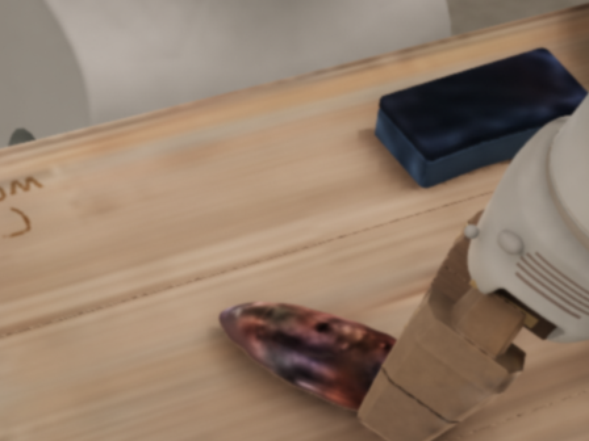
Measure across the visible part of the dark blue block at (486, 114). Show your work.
Real size ~ 12.9 cm
Edge pixels: (386, 148), (579, 84)
Size in pixels = sqrt((579 - 386)**2 + (148 - 84)**2) = 203 px
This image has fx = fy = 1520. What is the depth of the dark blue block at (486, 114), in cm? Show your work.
Depth = focal length * real size / size in pixels = 1520 * 12.9 / 203 = 96.6 cm
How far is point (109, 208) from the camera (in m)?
0.88
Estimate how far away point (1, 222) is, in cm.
86.7
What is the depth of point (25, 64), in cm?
133.0
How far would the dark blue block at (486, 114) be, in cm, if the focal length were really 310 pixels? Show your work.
Depth = focal length * real size / size in pixels = 310 * 12.9 / 203 = 19.7 cm
